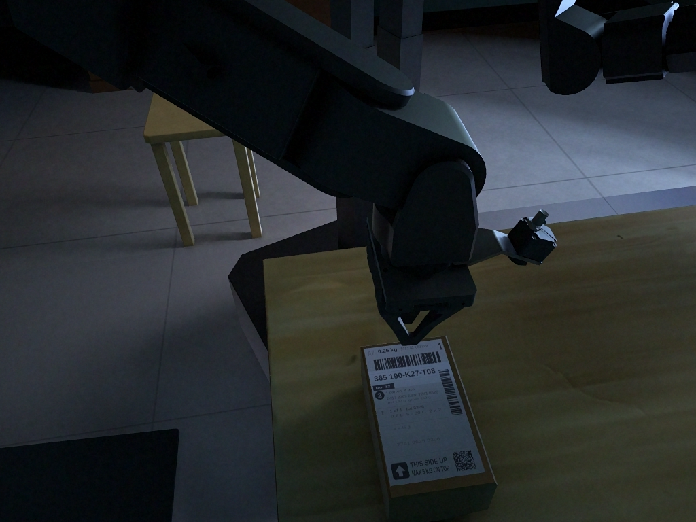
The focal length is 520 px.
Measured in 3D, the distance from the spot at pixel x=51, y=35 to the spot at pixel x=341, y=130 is 18 cm.
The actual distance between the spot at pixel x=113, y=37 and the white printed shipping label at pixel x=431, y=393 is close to 36 cm.
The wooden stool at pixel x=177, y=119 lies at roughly 159 cm from the camera.
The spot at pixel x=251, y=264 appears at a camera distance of 140 cm.
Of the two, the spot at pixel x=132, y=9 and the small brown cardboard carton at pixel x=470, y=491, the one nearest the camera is the spot at pixel x=132, y=9.
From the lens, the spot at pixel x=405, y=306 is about 36 cm away.
